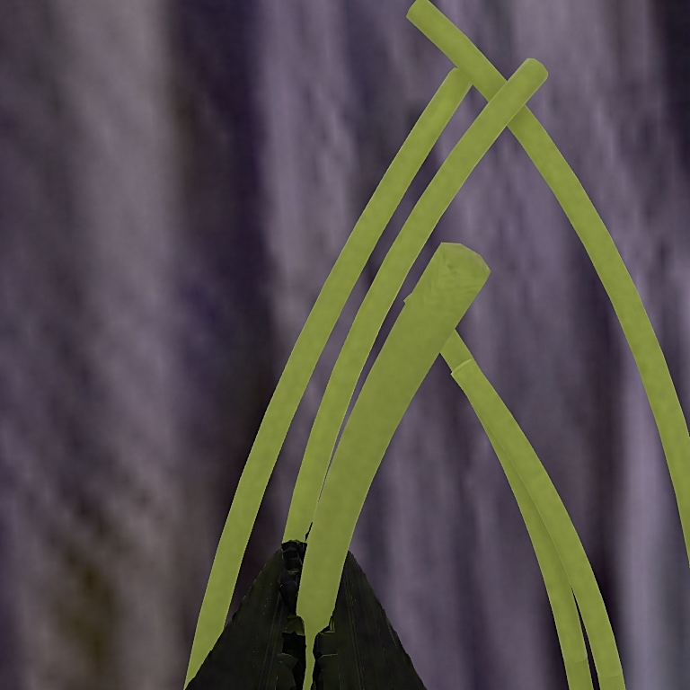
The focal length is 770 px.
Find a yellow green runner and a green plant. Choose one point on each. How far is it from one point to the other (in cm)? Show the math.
Yellow green runner: pixel (211, 616), depth ~ 10.3 cm
Green plant: pixel (463, 269), depth ~ 4.8 cm
Difference in the image plane ~ 4.8 cm
Depth difference = 10.3 - 4.8 = 5.5 cm
Distance = sqrt(difference in the image plane**2 + depth difference**2) = sqrt(4.8**2 + 5.5**2) = 7.3 cm
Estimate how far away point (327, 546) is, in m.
0.068
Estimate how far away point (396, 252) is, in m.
0.104
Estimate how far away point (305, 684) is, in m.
0.080
